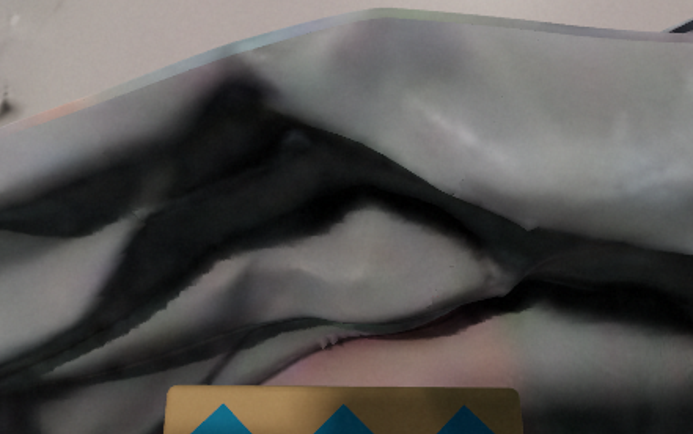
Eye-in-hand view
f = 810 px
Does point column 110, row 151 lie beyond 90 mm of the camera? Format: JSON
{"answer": true}

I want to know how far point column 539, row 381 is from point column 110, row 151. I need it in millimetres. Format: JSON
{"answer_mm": 156}

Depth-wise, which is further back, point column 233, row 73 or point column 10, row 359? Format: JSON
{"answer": "point column 10, row 359"}

